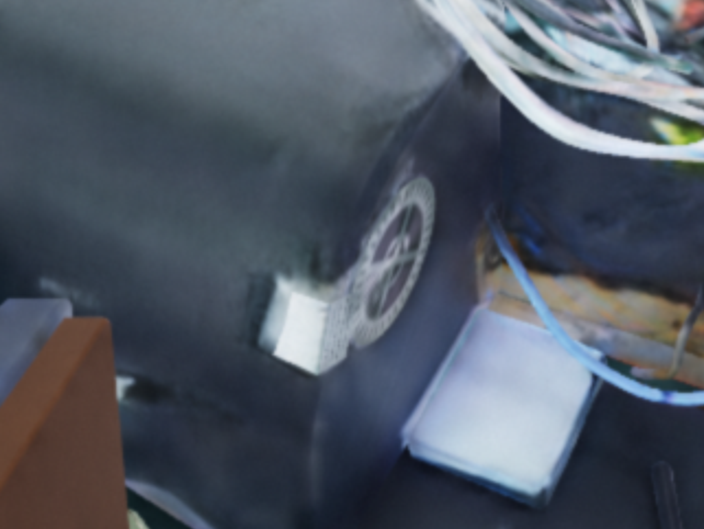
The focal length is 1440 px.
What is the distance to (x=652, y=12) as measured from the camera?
62.9 centimetres

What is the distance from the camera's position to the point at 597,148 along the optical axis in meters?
0.52

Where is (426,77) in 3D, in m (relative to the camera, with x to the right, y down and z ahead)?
(0.028, -0.068, 0.531)

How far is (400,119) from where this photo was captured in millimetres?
524

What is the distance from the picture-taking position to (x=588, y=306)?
68.0cm

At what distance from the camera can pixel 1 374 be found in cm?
8.9

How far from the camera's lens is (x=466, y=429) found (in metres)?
0.64

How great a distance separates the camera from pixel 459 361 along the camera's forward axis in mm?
661

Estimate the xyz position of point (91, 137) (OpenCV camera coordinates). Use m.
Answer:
(-0.095, -0.046, 0.538)

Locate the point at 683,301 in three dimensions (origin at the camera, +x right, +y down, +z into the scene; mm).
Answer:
(151, 17, 648)

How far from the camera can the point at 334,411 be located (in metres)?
0.56

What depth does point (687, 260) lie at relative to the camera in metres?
0.63

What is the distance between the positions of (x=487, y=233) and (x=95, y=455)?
562 millimetres
